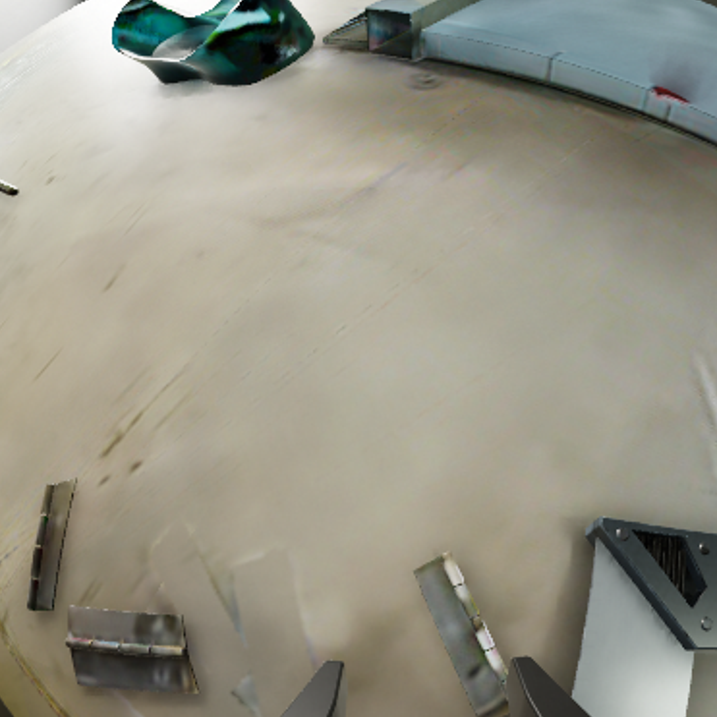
### Estimate the distance that separates the blue-grey panel at 646,41 and the surface at 596,688. [meters] Leave out the unit.
0.470

### Depth of the surface at 213,24 from the viewer? [meters] Leave out the unit.
0.359

### depth from camera for the surface at 103,636
[meters] Leave out the unit.
0.127

### Along the viewing direction, how far away is the surface at 460,582? [meters] Leave out the unit.
0.126

### Looking at this photo, what's the depth of the surface at 464,53? [meters] Leave out the unit.
0.294

